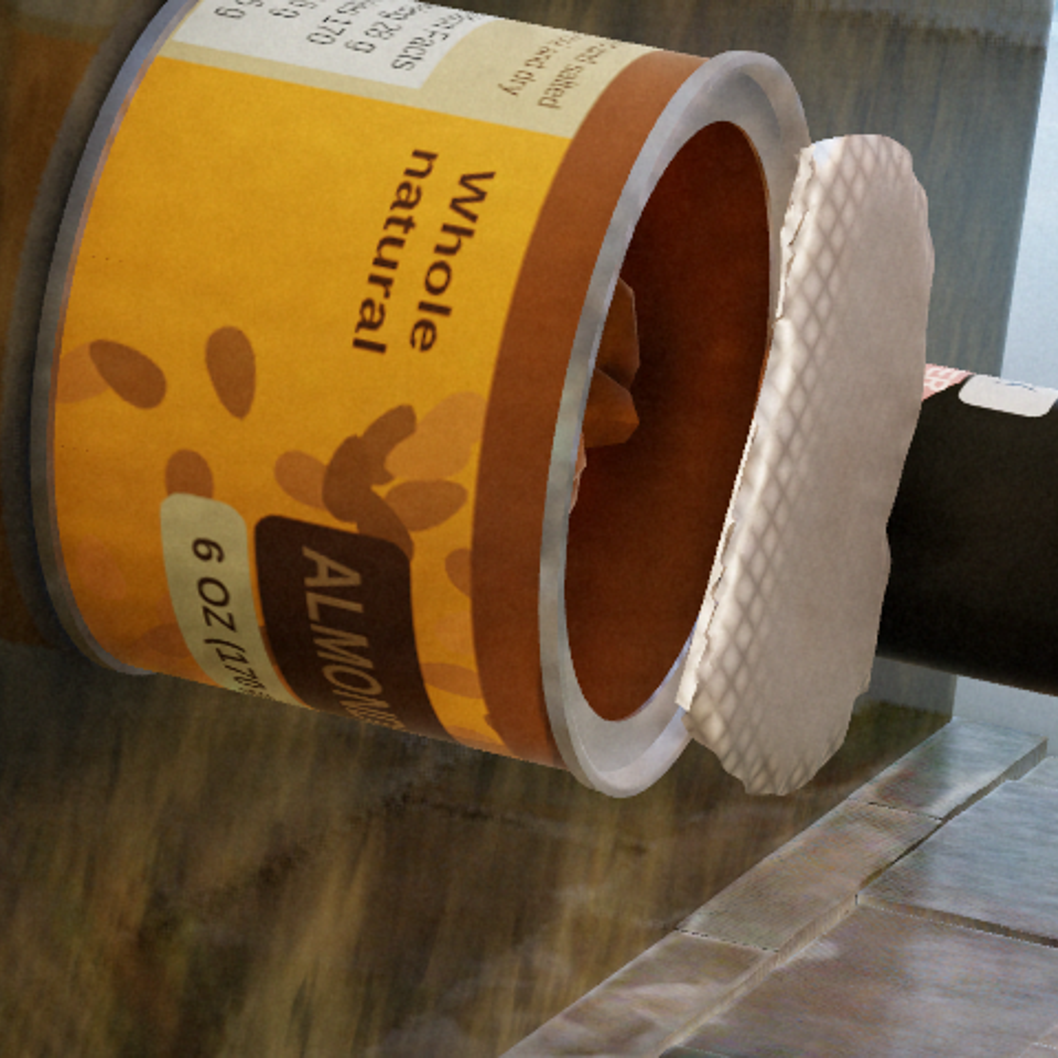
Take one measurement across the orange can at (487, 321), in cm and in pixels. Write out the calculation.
True size ≈ 8.0 cm
Edges: (411, 733), (543, 26)
Apparent size = √((543 − 411)² + (733 − 26)²) = 719 px
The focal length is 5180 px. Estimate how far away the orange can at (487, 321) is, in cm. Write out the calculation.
Depth = focal length × true size / apparent size = 5180 × 8.0 / 719 = 57.6 cm
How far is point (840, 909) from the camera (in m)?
0.882
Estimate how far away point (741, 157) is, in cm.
61.0
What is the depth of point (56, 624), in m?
0.585
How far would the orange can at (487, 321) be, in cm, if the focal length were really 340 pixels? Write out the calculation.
Depth = focal length × true size / apparent size = 340 × 8.0 / 719 = 3.8 cm
